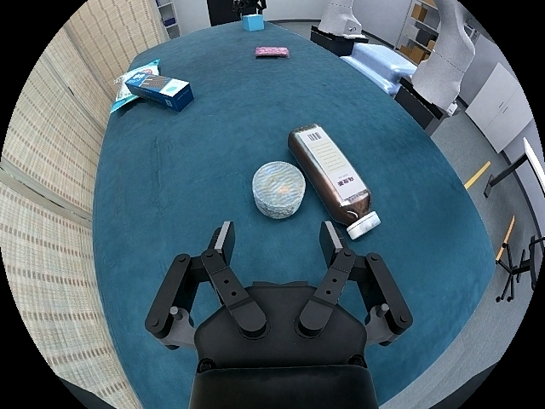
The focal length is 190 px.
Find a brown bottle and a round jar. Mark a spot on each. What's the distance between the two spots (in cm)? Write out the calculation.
Brown bottle: at (315, 146), depth ≈ 23.0 cm
Round jar: at (272, 214), depth ≈ 22.0 cm
Offset across the image ≈ 10.2 cm
Depth offset = 23.0 - 22.0 = 1.0 cm
Straight-line distance = √(offset across the image² + depth offset²) = √(10.2² + 1.0²) = 10.2 cm
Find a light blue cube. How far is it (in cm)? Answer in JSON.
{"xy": [254, 25], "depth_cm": 54.0}
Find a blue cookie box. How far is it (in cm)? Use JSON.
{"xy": [174, 89], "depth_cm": 29.0}
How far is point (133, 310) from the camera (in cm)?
18.0
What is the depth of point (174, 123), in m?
0.310
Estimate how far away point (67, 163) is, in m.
0.279
